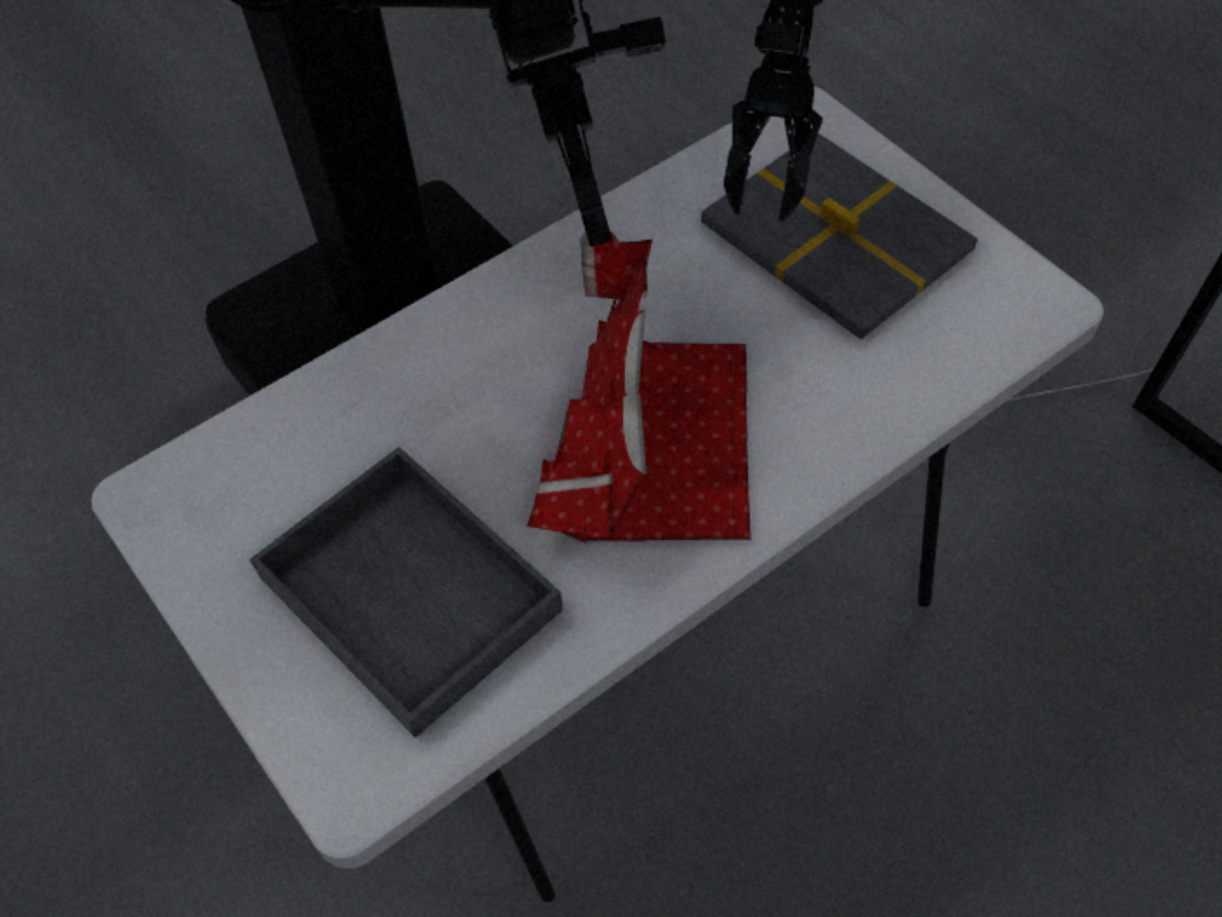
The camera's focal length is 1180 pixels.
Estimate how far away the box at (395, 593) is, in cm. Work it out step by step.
Actual size: about 22.7 cm
Edges: (333, 654), (476, 515)
Apparent size = sqrt((476 - 333)^2 + (654 - 515)^2) = 199 px
Distance from the camera = focal length * actual size / apparent size = 1180 * 22.7 / 199 = 134.6 cm
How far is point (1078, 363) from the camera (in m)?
2.457
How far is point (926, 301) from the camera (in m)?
1.567
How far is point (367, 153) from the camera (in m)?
1.829
